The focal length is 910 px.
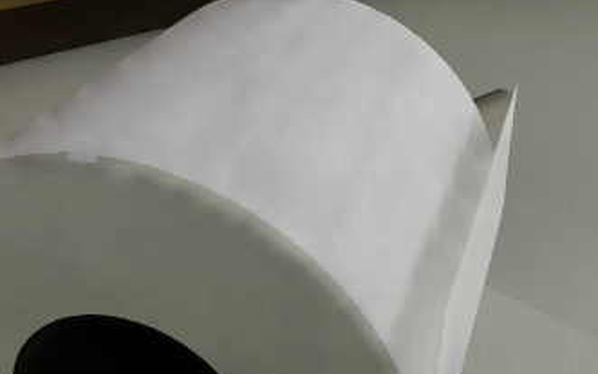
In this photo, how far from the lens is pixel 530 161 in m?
0.601

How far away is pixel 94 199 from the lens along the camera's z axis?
14.1 cm

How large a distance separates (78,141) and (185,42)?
5.3cm

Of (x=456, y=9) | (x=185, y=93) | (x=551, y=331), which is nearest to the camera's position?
(x=185, y=93)

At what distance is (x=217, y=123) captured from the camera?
15.2 centimetres

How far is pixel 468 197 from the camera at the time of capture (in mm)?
195

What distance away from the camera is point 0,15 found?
0.821 meters

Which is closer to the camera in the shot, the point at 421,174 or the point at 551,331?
the point at 421,174

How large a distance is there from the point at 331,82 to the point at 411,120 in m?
0.019

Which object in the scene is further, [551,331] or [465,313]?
[551,331]

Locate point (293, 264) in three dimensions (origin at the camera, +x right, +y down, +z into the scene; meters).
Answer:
(-0.001, 0.012, 0.135)

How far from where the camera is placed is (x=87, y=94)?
169 millimetres

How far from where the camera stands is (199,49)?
0.598 ft

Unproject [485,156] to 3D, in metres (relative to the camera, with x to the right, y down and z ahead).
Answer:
(0.044, -0.007, 0.216)

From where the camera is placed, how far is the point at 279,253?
0.442 ft

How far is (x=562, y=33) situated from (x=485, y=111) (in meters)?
0.417

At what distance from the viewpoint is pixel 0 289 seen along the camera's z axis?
156 millimetres

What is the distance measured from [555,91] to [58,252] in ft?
2.060

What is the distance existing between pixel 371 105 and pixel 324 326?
56mm

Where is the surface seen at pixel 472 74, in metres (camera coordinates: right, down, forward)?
(0.142, -0.092, 0.748)

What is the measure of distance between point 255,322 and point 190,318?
1.1 centimetres

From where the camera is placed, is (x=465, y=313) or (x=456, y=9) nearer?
(x=465, y=313)

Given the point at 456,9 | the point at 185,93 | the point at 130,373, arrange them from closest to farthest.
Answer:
the point at 185,93 < the point at 130,373 < the point at 456,9
